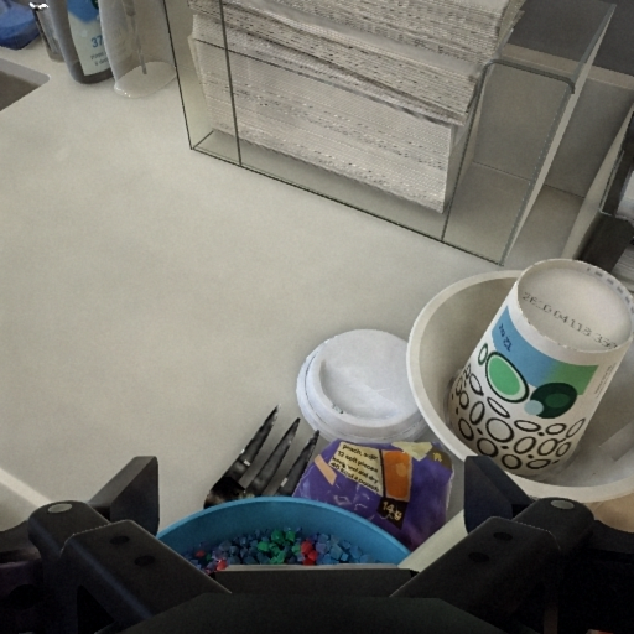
Give me the in-plane correction for aiming the gripper at the clear holder at (482, 192). [millimeters] Leave out the unit. Positive means left and down. [-120, -122]
what's the in-plane offset to point (592, 360) from the tool tip's line
[millimeters] Leave out the unit. Count left and down as positive. [-129, -22]
Which way is point (265, 534) from the fingertips, left or right, and how far in millimeters? Leave out the unit. Use signs: + is left. 24
I want to know the distance between the gripper fingertips and point (604, 48). [millimeters] Leave out the unit. 422
